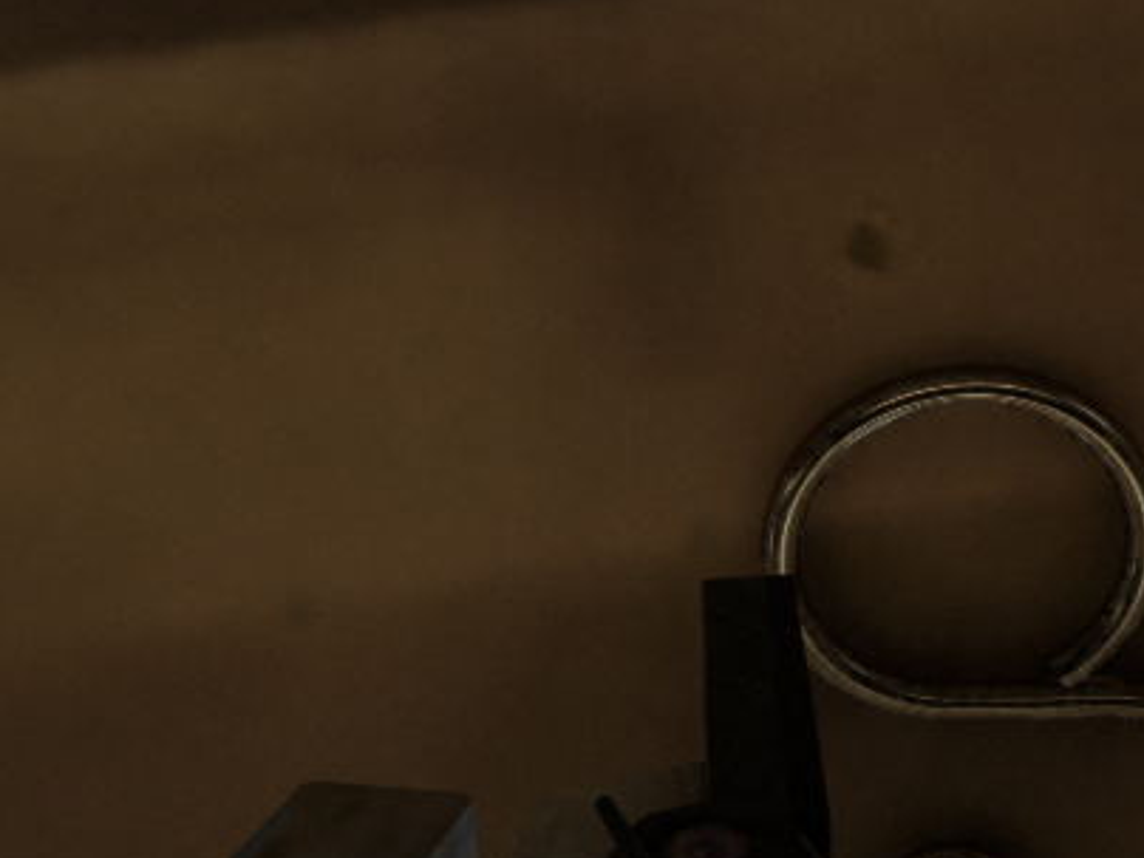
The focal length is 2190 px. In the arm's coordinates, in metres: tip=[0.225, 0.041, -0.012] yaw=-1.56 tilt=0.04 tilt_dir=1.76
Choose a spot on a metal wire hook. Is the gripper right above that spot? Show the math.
Metal wire hook: pixel (1100, 423)
Where the gripper would land: (1035, 526)
Gap right in the image ~ 0.005 m
Gap up in the image ~ 0.011 m
Image right, in the arm's axes = (cos(yaw), sin(yaw)) = (cos(-1.56), sin(-1.56)) = (0.011, -1.000)
Image up, in the arm's axes = (-sin(yaw), cos(yaw)) = (1.000, 0.011)
Move = gap right * image right + gap up * image up = 0.005 * (0.011, -1.000) + 0.011 * (1.000, 0.011) = (0.011, -0.005) m
Goal = tip + move = (0.225, 0.041) + (0.011, -0.005) = (0.236, 0.036) m
Distance to move = sqrt(0.011**2 + (-0.005)**2) = 0.012 m
Lined up (within 0.02 m)? 0.012 < 0.02, so yes
